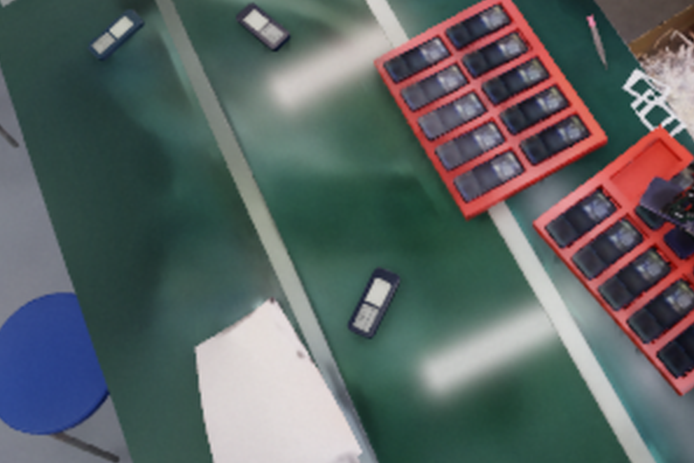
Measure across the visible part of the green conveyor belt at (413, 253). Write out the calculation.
Physical size: about 36.8 cm
Opposite edges: (313, 311), (487, 212)
Apparent size = sqrt((487 - 313)^2 + (311 - 212)^2) = 200 px
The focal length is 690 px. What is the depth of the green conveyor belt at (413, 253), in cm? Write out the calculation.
Depth = focal length * physical size / apparent size = 690 * 36.8 / 200 = 127.0 cm
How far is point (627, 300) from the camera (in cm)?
115.6
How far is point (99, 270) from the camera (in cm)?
133.1
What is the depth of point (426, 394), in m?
1.193
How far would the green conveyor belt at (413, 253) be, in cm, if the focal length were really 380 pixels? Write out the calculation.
Depth = focal length * physical size / apparent size = 380 * 36.8 / 200 = 69.9 cm
